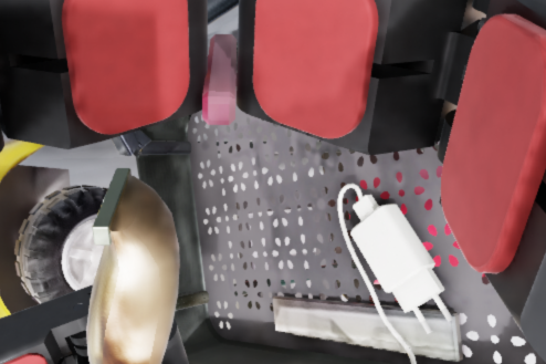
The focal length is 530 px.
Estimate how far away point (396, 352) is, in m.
0.380
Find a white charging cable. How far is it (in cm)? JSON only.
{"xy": [369, 204], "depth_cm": 37.1}
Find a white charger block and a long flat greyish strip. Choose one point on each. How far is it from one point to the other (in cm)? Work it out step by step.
White charger block: at (390, 241), depth ≈ 35.3 cm
Long flat greyish strip: at (319, 318), depth ≈ 42.5 cm
Offset in the image plane ≈ 7.5 cm
Depth offset = 42.5 - 35.3 = 7.2 cm
Distance = √(offset in the image plane² + depth offset²) = √(7.5² + 7.2²) = 10.4 cm
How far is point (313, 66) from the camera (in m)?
0.115
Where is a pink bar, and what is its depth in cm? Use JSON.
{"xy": [219, 71], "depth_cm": 13.7}
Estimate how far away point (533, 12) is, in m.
0.069
